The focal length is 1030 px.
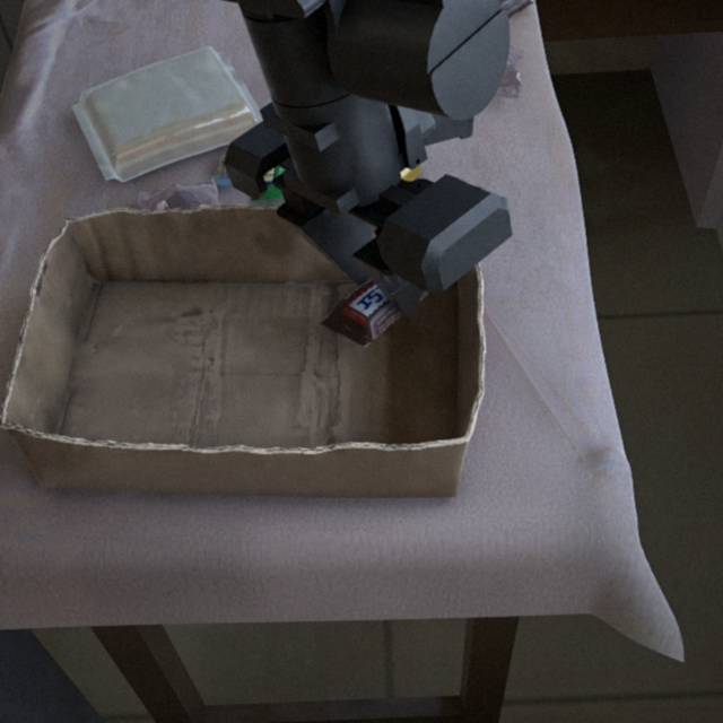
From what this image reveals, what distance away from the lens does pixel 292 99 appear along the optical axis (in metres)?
0.511

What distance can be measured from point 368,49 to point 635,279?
4.067 feet

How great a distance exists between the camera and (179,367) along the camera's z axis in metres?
0.658

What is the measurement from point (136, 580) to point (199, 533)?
0.051 metres

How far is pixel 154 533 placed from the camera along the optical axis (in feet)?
1.987

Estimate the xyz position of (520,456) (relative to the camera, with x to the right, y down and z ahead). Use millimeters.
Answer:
(95, 57, 617)

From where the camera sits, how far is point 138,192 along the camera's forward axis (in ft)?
2.503

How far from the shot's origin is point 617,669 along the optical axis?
1259 millimetres

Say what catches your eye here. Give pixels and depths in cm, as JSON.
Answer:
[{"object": "packaged bread", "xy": [157, 130], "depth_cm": 75.4}, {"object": "brown chocolate bar", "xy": [357, 315], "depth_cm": 61.0}]

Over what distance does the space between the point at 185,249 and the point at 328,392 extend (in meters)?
0.140

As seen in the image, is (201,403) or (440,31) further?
(201,403)

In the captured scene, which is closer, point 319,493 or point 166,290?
point 319,493

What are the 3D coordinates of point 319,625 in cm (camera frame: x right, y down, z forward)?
(-5.4, 33.4, 131.0)

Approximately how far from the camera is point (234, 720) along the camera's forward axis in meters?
1.056

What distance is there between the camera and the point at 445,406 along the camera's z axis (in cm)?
63.1

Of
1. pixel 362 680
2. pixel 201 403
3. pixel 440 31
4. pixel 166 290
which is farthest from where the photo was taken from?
pixel 362 680

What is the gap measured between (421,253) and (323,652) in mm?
889

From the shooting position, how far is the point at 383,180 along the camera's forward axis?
21.61 inches
